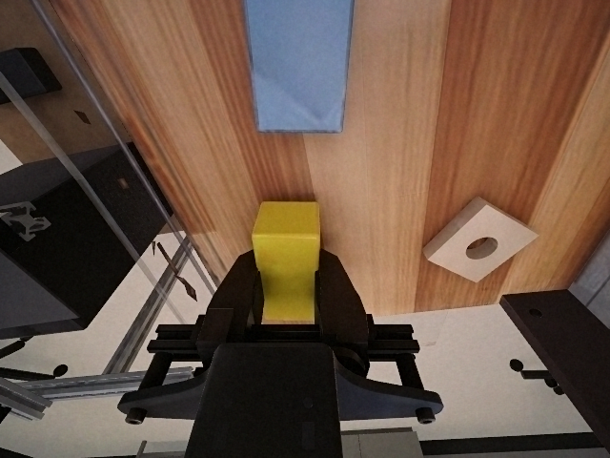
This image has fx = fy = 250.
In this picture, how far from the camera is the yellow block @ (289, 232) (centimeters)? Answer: 10.4 cm.
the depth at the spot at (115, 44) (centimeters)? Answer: 9.5 cm.
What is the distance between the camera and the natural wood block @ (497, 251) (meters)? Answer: 0.145 m.
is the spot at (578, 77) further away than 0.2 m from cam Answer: No.
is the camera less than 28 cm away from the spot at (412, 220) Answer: Yes.
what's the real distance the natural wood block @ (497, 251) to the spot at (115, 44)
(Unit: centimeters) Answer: 20.7 cm.
